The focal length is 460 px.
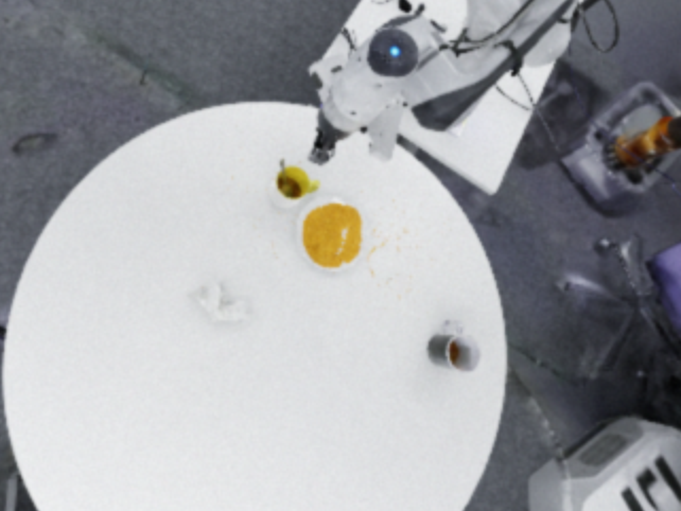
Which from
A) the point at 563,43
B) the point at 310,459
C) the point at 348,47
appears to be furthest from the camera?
the point at 348,47

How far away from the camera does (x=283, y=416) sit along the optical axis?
1.087 m

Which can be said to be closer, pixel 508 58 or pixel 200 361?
pixel 508 58

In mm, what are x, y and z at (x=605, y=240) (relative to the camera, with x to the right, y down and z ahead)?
(1231, -84, 2295)

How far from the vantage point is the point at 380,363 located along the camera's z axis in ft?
3.868

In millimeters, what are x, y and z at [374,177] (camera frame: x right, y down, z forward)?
(85, -216, 1237)

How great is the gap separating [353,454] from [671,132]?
185.5 cm

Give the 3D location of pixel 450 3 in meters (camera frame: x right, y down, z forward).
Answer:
(0.328, -0.766, 1.355)

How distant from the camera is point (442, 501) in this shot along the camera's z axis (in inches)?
46.75

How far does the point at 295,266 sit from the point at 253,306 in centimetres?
14.2

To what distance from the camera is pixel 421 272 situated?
1.245 metres

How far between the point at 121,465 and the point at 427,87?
94.7 centimetres

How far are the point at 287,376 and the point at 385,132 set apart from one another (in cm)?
62.4

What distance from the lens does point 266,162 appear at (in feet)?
3.754

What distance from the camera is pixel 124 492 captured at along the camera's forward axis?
37.97 inches

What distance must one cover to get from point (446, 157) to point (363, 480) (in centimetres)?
83.7

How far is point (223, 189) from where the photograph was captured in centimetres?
110.1

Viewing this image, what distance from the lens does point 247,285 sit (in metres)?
1.094

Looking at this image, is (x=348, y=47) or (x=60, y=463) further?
(x=348, y=47)

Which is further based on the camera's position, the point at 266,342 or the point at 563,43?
the point at 266,342

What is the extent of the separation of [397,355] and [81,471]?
0.741 meters

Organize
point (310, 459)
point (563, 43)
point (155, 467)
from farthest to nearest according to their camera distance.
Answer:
point (310, 459) → point (155, 467) → point (563, 43)

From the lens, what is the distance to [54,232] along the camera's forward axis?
0.967 metres
